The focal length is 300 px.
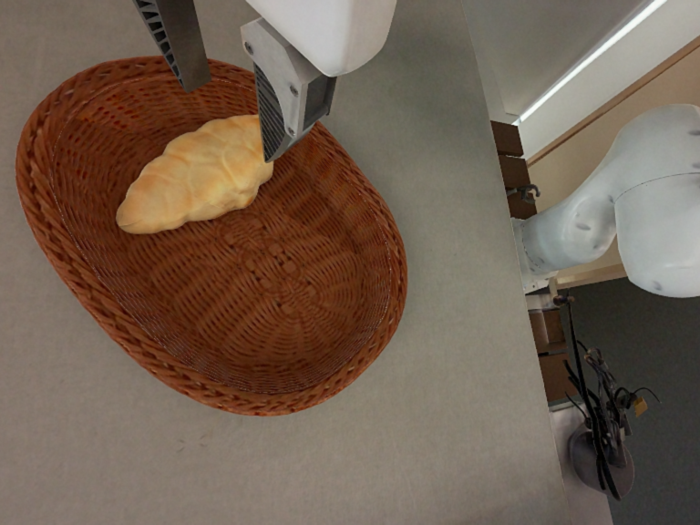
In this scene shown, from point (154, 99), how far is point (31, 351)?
0.787 feet

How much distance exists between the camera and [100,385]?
28.2cm

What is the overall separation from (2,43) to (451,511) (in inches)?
25.41

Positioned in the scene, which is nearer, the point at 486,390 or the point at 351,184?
the point at 351,184

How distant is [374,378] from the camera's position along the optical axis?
32.7 centimetres

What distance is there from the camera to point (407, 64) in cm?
45.6

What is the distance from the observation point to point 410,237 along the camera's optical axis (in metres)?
0.381

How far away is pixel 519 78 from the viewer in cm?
103.7

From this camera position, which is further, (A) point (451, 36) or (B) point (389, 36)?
(A) point (451, 36)

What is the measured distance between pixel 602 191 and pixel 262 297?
46.7 cm

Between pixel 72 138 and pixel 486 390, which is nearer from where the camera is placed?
pixel 72 138

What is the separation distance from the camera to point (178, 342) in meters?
0.278

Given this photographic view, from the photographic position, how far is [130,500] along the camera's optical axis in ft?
0.873

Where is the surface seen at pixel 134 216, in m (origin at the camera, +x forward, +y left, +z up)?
(0.290, 0.181, 0.040)

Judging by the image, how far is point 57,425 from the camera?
10.64 inches

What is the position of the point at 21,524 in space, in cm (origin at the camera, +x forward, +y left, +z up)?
(25.3, 22.9, -18.7)

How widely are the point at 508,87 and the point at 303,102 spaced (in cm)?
126.8
